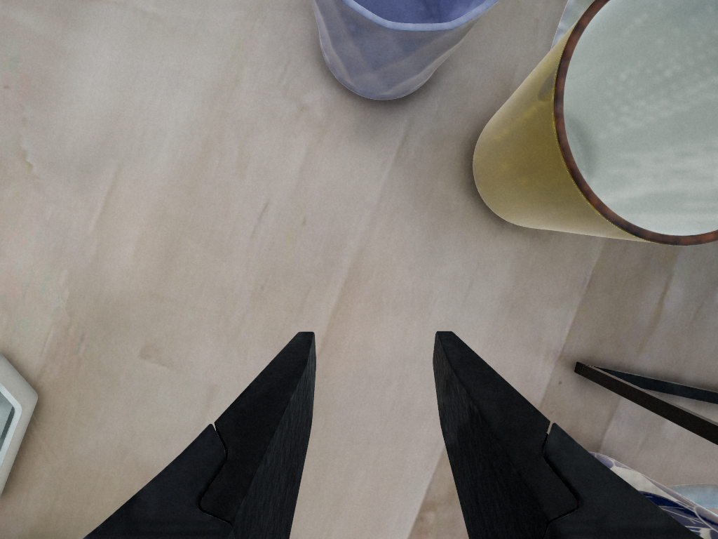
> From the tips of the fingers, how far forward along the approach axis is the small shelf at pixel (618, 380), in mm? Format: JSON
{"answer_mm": 96}
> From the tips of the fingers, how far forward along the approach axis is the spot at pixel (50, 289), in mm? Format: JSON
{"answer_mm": 129}
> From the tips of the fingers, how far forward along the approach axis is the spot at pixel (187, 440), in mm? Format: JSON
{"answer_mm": 95}
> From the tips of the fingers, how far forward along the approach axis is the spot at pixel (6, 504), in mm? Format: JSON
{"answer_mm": 73}
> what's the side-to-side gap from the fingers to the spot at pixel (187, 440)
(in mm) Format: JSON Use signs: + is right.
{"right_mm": -105}
